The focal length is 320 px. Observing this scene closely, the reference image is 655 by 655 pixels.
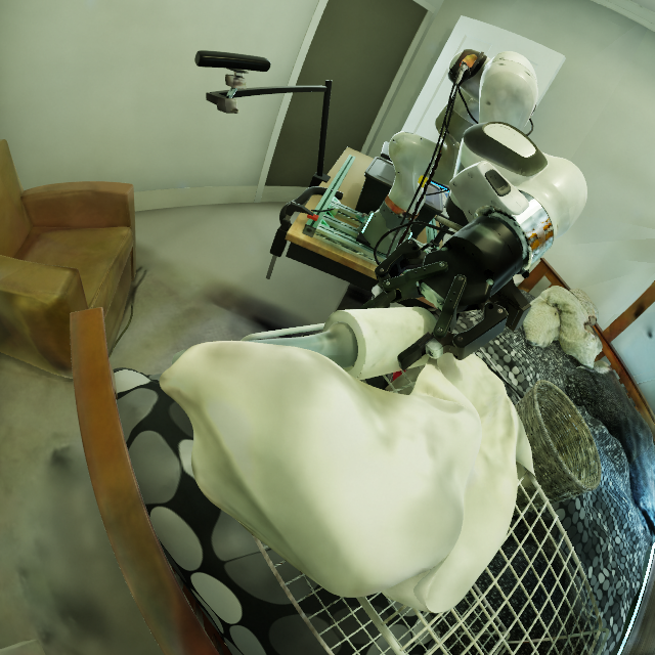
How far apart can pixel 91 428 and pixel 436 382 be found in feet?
1.420

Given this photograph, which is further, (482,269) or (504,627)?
(504,627)

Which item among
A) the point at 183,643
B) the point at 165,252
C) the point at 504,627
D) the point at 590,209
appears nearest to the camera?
the point at 183,643

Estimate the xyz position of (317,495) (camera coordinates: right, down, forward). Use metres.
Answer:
(-0.004, 0.077, 0.132)

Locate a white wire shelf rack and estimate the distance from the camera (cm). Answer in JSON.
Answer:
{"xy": [261, 547], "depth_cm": 31.4}

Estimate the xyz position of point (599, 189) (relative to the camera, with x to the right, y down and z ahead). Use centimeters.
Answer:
(154.4, -78.2, 124.3)

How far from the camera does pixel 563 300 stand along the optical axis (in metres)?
1.179

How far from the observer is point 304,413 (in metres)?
0.149

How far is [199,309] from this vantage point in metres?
1.661

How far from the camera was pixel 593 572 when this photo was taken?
1.829 feet

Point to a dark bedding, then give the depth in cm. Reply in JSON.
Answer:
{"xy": [602, 386], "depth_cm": 107.4}

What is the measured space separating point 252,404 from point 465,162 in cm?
36.8

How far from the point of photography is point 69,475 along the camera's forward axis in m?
0.905

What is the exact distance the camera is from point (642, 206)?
104.9cm

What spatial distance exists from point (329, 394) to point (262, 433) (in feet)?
0.129

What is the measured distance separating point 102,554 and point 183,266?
160.2cm

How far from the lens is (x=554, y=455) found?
0.438 meters

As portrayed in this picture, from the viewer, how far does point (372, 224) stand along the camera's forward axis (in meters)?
1.002

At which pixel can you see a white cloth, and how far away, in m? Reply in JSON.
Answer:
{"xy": [316, 432], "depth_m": 0.145}

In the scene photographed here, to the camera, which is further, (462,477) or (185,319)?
(185,319)
